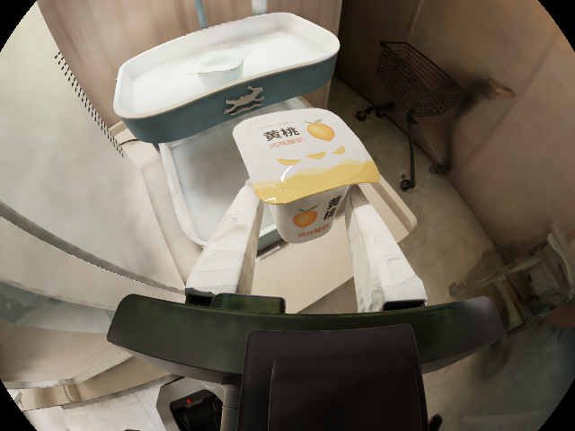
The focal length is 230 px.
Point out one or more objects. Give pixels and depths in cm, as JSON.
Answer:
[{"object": "yogurt cup", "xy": [292, 153], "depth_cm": 10.2}]

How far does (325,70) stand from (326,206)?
0.743ft

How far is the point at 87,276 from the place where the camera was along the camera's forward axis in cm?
12.1

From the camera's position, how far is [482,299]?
0.171ft

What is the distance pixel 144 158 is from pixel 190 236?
31.7cm

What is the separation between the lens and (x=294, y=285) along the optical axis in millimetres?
370

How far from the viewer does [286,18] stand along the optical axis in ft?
1.134

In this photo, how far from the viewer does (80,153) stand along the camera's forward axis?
0.603 ft

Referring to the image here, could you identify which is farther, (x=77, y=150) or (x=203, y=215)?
(x=203, y=215)

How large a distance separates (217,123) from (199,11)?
0.920ft

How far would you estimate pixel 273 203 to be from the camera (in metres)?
0.092

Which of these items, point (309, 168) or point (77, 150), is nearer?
point (309, 168)

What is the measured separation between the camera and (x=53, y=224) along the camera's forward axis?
0.104m

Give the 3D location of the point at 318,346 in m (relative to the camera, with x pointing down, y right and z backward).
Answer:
(0.026, 0.006, -0.039)

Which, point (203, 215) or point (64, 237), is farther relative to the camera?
point (203, 215)

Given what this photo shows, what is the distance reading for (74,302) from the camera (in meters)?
0.095

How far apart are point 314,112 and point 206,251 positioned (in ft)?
0.333

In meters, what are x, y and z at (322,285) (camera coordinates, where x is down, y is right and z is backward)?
(0.118, 0.060, -0.370)
